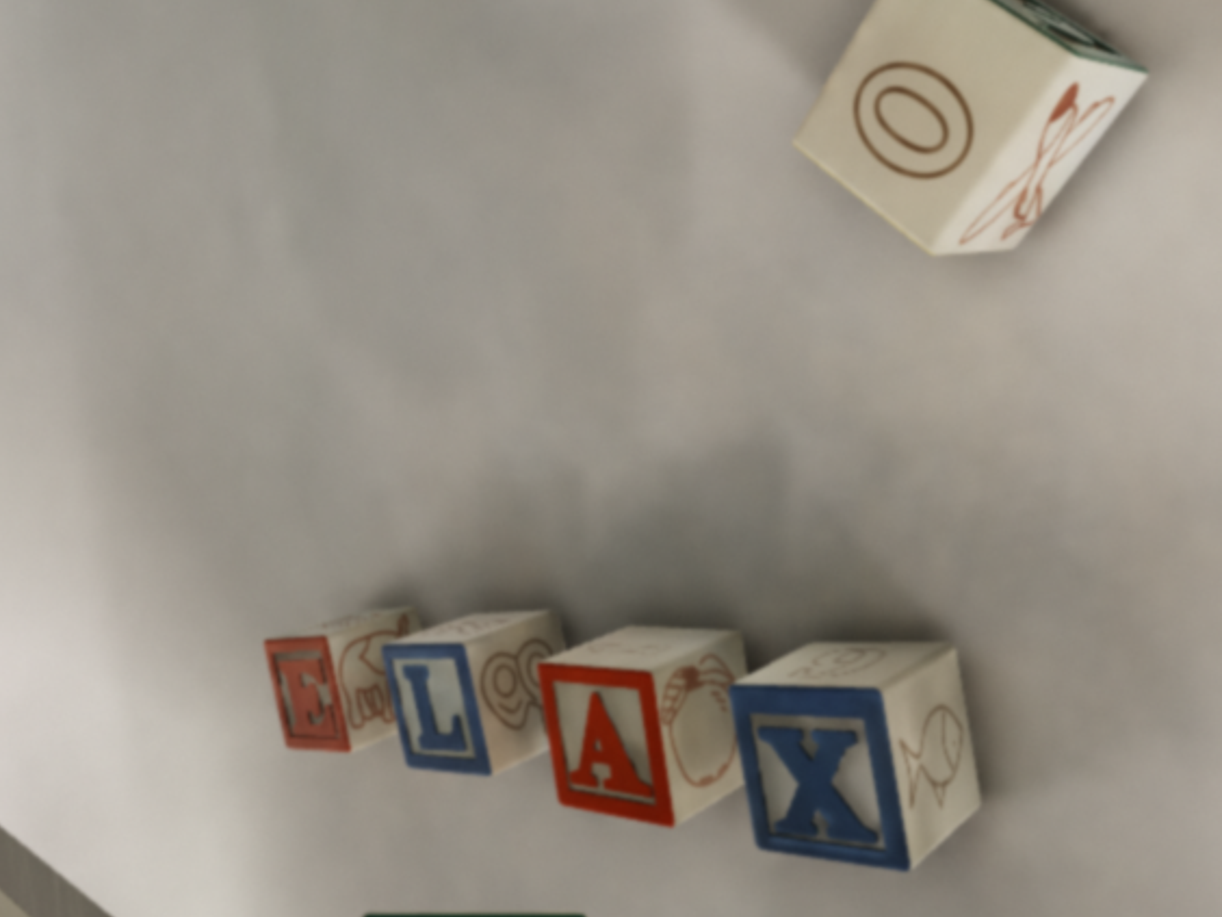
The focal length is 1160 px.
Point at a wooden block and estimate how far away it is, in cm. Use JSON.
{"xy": [889, 729], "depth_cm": 18.0}
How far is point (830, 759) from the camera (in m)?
0.188
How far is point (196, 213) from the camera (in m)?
0.353
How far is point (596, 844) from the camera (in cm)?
27.4
